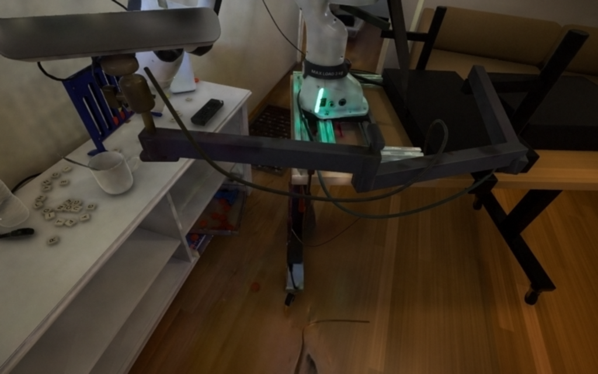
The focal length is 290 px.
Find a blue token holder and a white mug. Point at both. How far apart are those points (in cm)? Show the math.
Blue token holder: pixel (77, 94), depth ≈ 77.1 cm
White mug: pixel (115, 174), depth ≈ 74.8 cm
Offset in the image plane ≈ 24.3 cm
Depth offset = 77.1 − 74.8 = 2.3 cm
Total distance = √(offset in the image plane² + depth offset²) = √(24.3² + 2.3²) = 24.4 cm
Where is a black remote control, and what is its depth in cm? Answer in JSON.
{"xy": [204, 111], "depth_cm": 108.1}
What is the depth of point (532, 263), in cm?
131.2
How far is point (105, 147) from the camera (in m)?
0.942
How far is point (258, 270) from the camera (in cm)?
134.4
